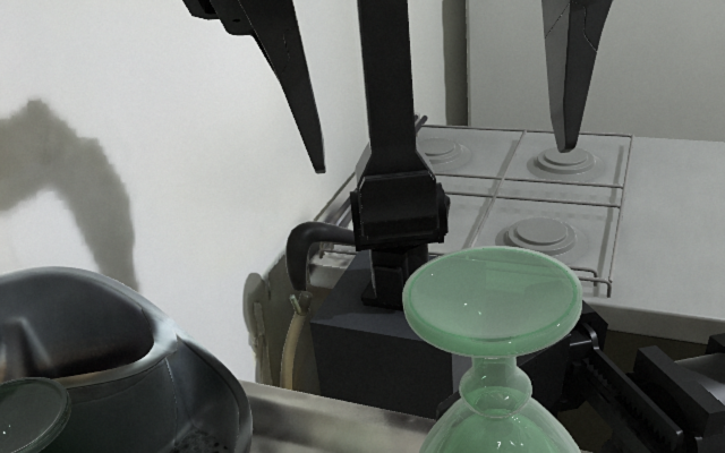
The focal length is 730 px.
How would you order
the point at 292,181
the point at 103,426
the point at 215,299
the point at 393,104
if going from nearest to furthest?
the point at 103,426 < the point at 393,104 < the point at 215,299 < the point at 292,181

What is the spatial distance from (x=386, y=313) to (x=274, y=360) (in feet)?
1.578

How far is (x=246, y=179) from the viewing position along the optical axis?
3.264 ft

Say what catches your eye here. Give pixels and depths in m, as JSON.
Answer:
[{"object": "light green goblet", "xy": [469, 287], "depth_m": 0.276}]

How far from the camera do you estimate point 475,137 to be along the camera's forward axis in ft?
4.327

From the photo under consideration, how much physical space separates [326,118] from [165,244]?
46.3cm

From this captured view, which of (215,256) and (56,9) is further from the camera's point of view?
(215,256)

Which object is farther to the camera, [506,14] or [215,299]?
[506,14]

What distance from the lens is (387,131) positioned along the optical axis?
608 millimetres

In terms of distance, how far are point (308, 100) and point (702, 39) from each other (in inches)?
61.70

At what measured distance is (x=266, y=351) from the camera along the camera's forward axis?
1105 millimetres

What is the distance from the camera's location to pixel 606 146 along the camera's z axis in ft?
4.056

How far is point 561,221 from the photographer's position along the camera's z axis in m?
1.010

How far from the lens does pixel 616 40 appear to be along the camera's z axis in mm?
1644

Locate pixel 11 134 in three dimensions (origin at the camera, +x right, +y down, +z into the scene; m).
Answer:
(-0.300, -0.079, 0.621)

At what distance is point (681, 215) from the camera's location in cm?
102.1

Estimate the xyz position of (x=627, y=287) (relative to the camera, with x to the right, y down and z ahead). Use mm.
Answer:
(324, 74, 888)

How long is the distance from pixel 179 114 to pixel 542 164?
601 millimetres
